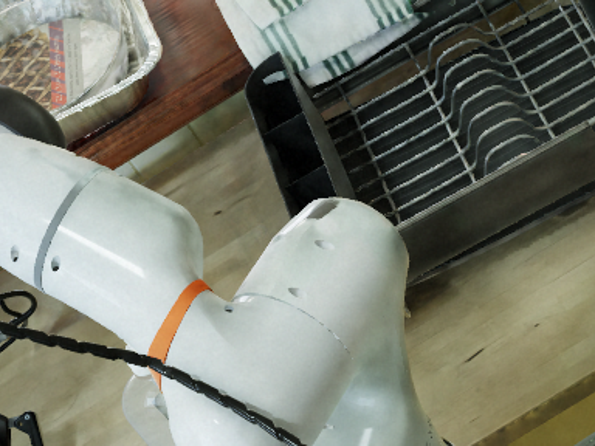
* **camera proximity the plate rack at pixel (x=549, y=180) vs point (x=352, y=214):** Point (x=352, y=214).
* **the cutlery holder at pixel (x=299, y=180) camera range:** 234 centimetres.
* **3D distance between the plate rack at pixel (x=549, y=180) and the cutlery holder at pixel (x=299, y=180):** 25 centimetres.
